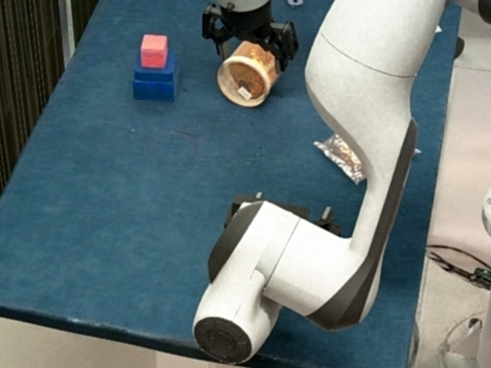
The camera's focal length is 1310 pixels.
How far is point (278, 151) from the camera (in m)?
1.958
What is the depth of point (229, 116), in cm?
202.1
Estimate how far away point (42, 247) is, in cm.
182.3
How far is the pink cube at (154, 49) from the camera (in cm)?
200.6
